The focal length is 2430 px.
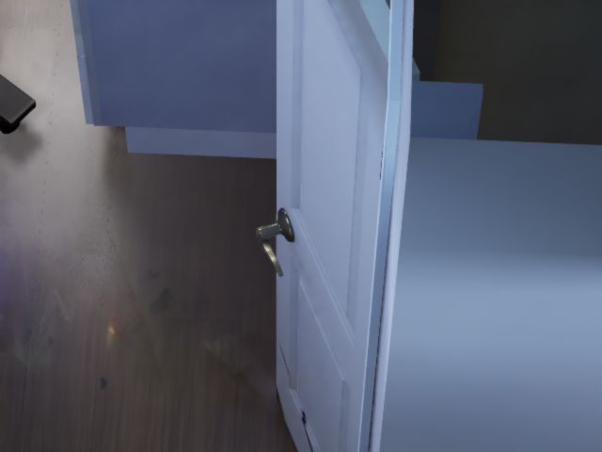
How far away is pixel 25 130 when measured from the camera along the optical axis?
558.2cm

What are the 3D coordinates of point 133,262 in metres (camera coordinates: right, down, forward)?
(-0.375, 0.081, 5.426)

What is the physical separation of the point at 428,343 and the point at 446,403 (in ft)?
0.656

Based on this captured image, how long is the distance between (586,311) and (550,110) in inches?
80.44

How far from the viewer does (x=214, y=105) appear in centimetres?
535.6

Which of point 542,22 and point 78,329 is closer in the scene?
point 542,22

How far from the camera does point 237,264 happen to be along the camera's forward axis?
5.426 meters

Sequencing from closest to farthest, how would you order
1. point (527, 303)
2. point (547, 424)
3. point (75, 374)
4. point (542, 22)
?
point (527, 303)
point (547, 424)
point (542, 22)
point (75, 374)

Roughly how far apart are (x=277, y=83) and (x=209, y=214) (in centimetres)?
144.3

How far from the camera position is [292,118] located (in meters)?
4.050

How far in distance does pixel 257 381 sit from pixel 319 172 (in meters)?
1.374

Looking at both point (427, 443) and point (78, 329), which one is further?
point (78, 329)

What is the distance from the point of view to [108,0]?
16.398ft

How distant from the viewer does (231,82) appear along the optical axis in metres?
5.264

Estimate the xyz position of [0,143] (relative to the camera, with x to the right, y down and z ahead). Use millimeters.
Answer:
(-688, -188, 5565)

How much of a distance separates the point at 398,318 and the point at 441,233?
0.250 metres

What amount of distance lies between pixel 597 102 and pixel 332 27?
1.672 metres

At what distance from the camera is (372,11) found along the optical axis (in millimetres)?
3322

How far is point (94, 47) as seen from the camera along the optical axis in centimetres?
516.3

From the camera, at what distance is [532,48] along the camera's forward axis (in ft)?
16.212

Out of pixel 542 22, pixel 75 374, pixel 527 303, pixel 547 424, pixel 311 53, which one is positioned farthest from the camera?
pixel 75 374

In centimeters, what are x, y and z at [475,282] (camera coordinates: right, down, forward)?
(22.2, 7.1, 309.0)
